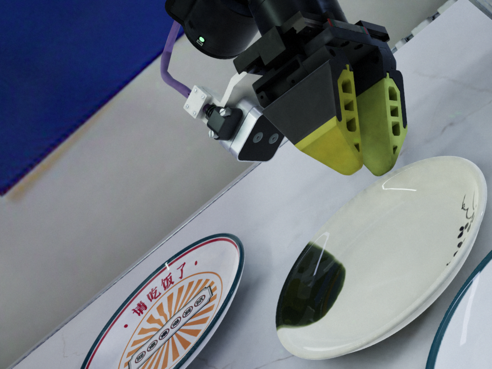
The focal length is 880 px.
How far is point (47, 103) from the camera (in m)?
0.893
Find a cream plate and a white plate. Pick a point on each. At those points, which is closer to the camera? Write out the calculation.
Cream plate: pixel (381, 294), depth ≈ 50.5 cm
White plate: pixel (179, 329), depth ≈ 67.0 cm
Compare the depths: 50.5 < 67.0
Answer: cream plate
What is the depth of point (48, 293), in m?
0.985
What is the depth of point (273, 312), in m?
0.598
